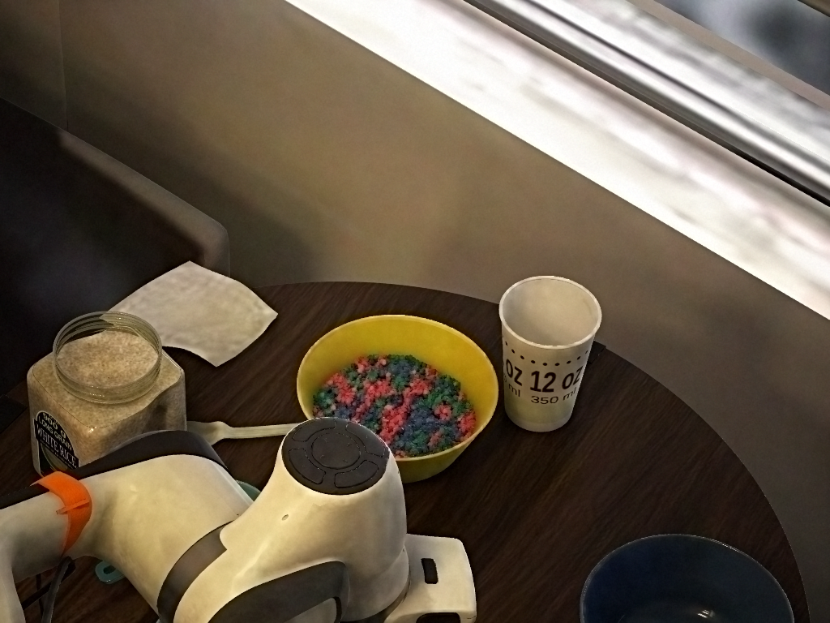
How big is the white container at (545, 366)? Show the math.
Real size ≈ 14.0 cm
Opposite edges: (549, 275), (549, 430)
Apparent size = 430 - 275 = 155 px
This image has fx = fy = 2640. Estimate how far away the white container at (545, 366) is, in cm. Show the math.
Distance from the camera = focal length * real size / apparent size = 2640 * 14.0 / 155 = 238.5 cm
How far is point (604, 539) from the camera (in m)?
2.280
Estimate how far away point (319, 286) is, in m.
2.485
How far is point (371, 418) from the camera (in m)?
2.313
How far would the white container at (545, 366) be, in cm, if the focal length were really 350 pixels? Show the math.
Distance from the camera = focal length * real size / apparent size = 350 * 14.0 / 155 = 31.6 cm
